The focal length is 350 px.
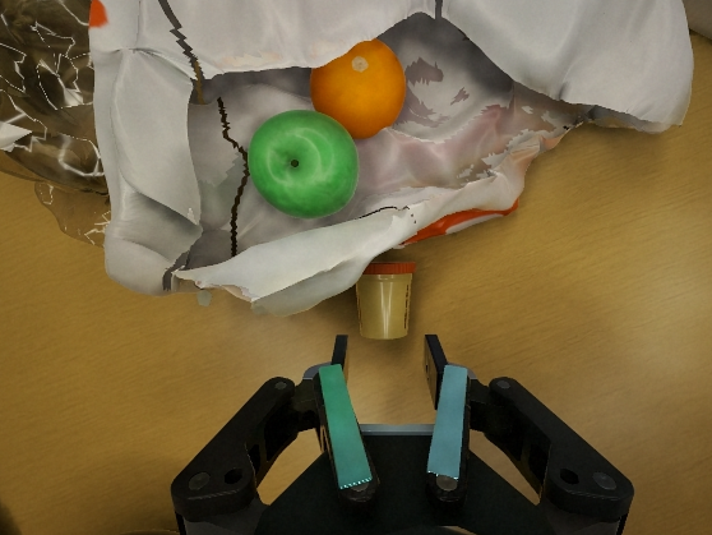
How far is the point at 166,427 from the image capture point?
0.957 feet

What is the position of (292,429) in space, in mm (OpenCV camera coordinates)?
(-27, 69, 150)

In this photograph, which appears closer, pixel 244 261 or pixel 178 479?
pixel 178 479

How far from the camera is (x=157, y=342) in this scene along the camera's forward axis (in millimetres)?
299

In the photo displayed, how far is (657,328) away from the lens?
278 mm

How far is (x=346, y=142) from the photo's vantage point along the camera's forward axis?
23.8 cm

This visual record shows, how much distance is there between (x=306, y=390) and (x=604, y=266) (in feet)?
0.89

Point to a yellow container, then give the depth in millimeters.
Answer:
[382, 293], 250 millimeters

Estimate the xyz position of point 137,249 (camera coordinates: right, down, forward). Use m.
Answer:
(-0.121, -0.010, 0.198)

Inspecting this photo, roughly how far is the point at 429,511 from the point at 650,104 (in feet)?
0.88

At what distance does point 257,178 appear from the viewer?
241mm

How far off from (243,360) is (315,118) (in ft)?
0.65

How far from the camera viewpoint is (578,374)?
0.28 m

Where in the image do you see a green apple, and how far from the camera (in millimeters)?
(322, 164), 229 millimeters

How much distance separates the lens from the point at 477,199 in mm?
247

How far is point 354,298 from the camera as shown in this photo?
0.29 meters

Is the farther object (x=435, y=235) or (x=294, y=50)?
(x=435, y=235)

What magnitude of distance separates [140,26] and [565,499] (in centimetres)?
26.5

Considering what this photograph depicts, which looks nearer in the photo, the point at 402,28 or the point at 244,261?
the point at 244,261
